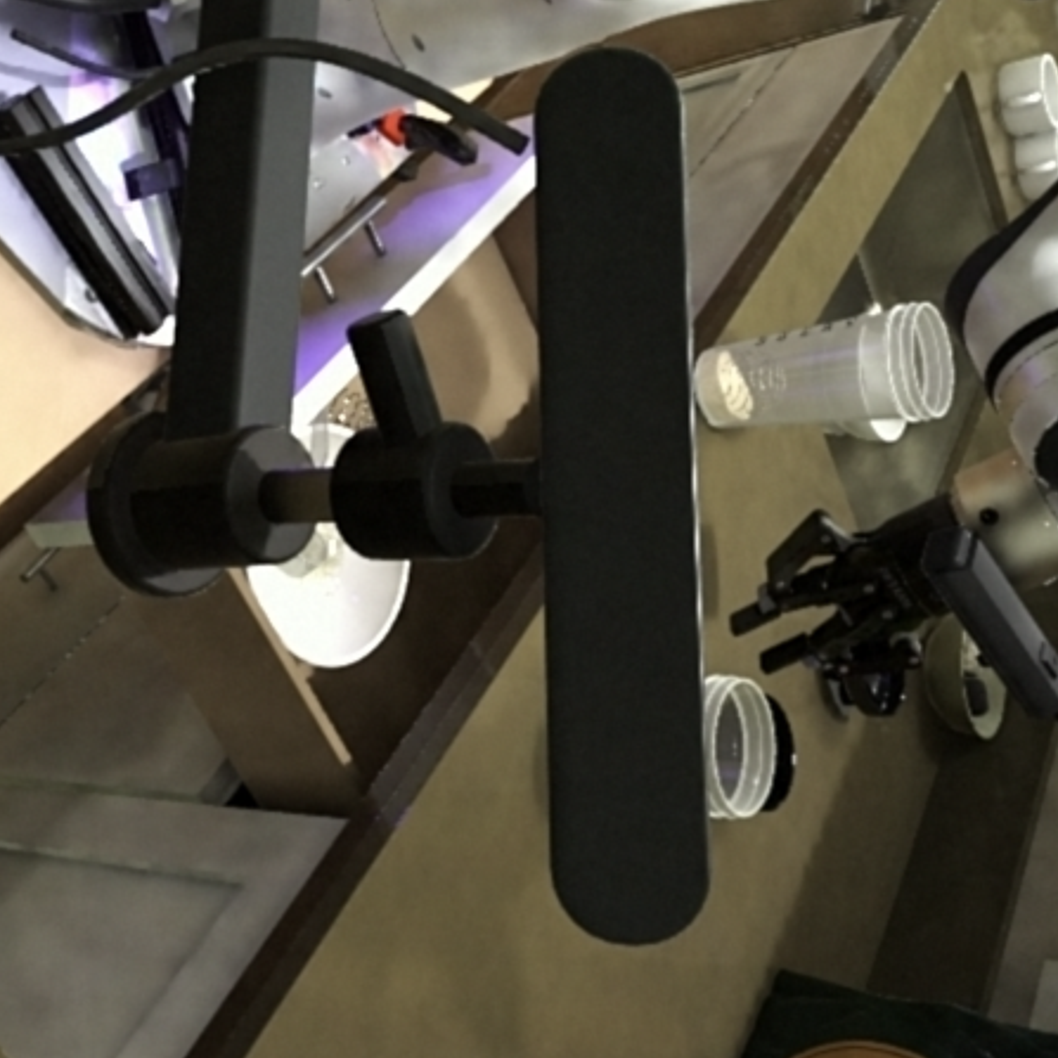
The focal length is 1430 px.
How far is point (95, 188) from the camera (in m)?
0.854
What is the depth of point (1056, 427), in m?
0.814
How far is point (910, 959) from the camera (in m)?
1.371
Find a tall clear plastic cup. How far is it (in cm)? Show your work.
Location: (865, 375)
Opposite edges: (815, 327), (831, 423)
Size in pixels = sqrt((831 - 815)^2 + (423 - 327)^2) = 97 px
Physical size ≈ 7.8 cm
Depth = focal length * physical size / size in pixels = 1430 * 7.8 / 97 = 115.0 cm
